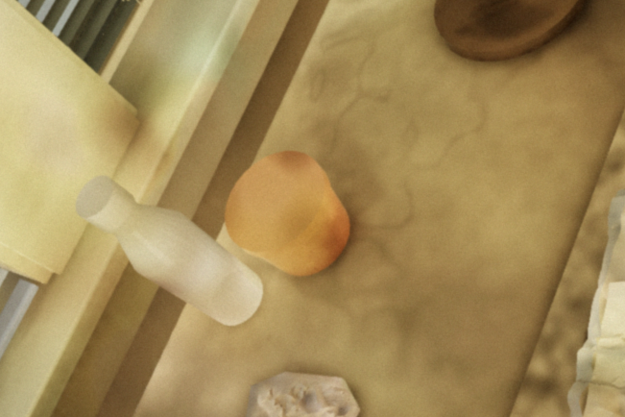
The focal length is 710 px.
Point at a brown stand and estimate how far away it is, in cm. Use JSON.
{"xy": [478, 9], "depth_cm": 46.5}
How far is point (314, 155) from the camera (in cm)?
51.0
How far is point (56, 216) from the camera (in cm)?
61.3
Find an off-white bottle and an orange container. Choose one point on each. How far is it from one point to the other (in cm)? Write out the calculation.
Off-white bottle: pixel (195, 276), depth ~ 42.2 cm
Orange container: pixel (297, 202), depth ~ 43.1 cm
Gap across the image ~ 7.6 cm
Depth gap = 43.1 - 42.2 = 0.9 cm
Distance = sqrt(gap across the image**2 + depth gap**2) = sqrt(7.6**2 + 0.9**2) = 7.7 cm
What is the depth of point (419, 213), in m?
0.44
